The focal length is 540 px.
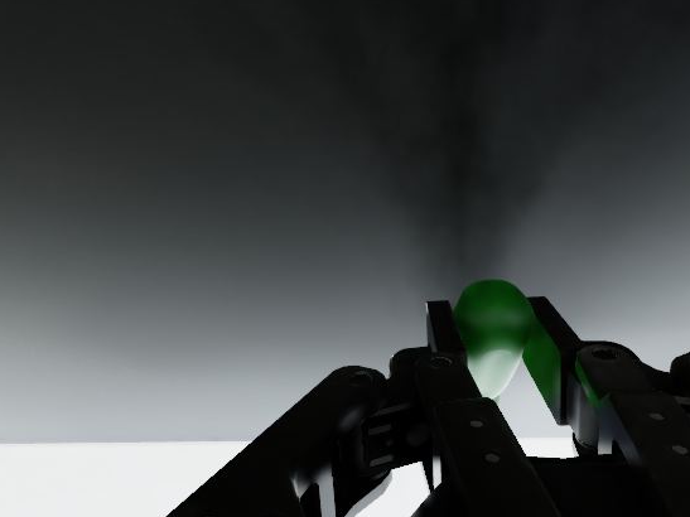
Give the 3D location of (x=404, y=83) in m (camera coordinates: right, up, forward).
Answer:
(0.013, 0.038, 0.117)

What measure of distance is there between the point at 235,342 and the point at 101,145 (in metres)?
0.134

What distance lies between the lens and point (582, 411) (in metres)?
0.124

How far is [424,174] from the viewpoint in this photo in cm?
14.4

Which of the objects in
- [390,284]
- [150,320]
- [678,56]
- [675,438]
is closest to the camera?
[675,438]

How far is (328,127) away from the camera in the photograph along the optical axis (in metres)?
0.129

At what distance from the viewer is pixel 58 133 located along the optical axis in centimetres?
13.1

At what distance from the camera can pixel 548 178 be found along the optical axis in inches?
5.71

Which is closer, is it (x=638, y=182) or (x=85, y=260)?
(x=638, y=182)

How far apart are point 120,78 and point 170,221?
55mm

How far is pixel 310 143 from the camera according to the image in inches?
5.26

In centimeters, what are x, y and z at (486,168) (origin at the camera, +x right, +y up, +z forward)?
(3.7, 2.4, 14.2)

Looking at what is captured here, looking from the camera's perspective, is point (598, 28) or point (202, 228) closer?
point (598, 28)

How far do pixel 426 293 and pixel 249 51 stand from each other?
12.2 cm

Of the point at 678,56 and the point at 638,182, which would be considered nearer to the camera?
the point at 678,56

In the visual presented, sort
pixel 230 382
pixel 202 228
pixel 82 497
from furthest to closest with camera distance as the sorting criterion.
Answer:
pixel 82 497 → pixel 230 382 → pixel 202 228

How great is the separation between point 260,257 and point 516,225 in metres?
0.083

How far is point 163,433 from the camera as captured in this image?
0.414 meters

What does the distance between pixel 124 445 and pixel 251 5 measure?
424mm

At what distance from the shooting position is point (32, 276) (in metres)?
0.196

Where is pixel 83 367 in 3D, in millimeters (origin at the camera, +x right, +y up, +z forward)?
(-133, -55, 282)

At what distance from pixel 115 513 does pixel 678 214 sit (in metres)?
0.427

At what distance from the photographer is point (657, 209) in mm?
158
